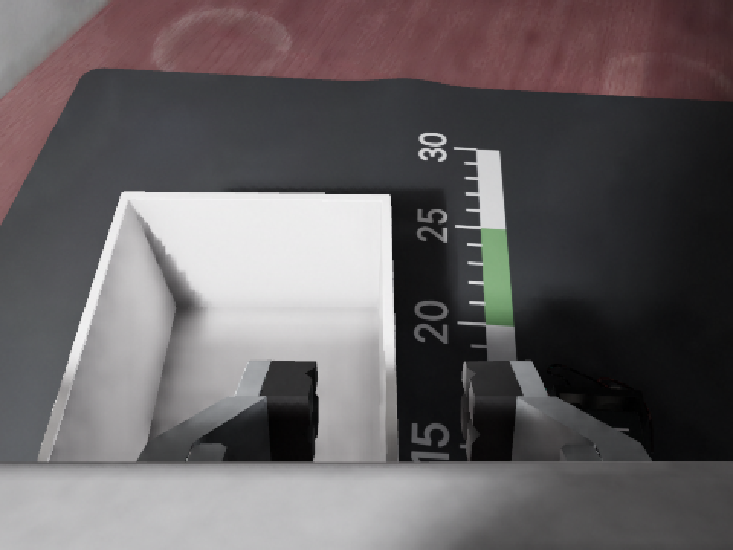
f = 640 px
Next: the small black battery pack at column 603, row 408 or the surface at column 420, row 107, which is closer to the camera?
small black battery pack at column 603, row 408

How much distance lies between the surface at column 463, row 25 and the small black battery pack at column 603, row 408, point to point? [meters] Just the number.
0.25

Of the surface at column 125, row 272 and the surface at column 284, row 306, which is a longer way from the camera?
surface at column 284, row 306

What's the depth of the surface at column 677, row 309 in this frame? [meters] Just the number.
0.25

Say which is nearer to the lens: the surface at column 474, row 549 or the surface at column 463, row 25.
surface at column 474, row 549

What distance separates the surface at column 503, row 51 from the camera? [meters] Just the number.
0.36

